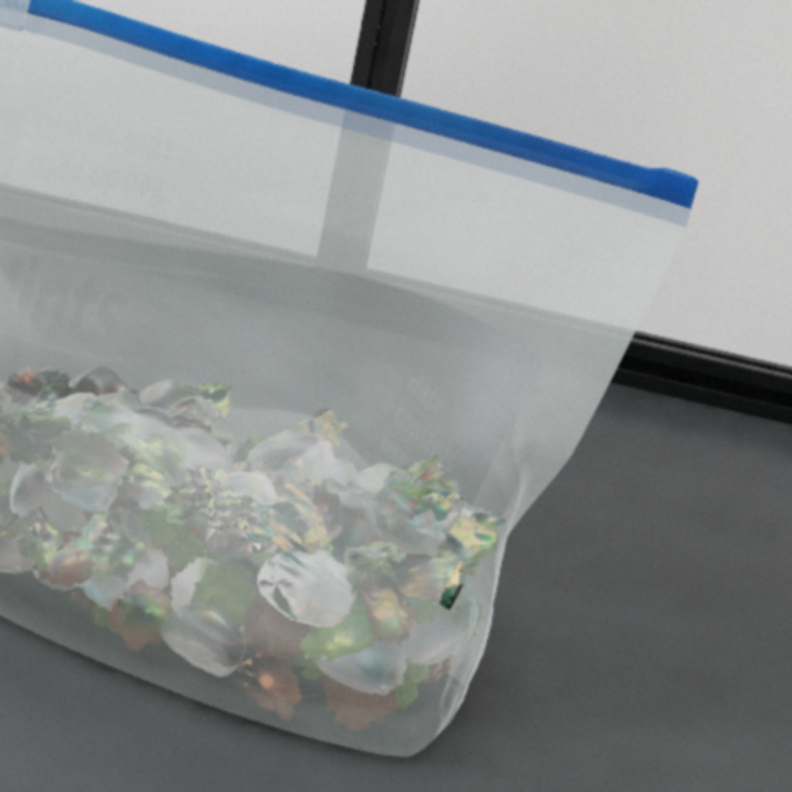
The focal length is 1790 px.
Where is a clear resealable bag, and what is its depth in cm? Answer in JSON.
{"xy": [391, 291], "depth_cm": 41.9}
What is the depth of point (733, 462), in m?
0.70
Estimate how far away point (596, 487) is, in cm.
64.6
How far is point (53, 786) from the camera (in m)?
0.40
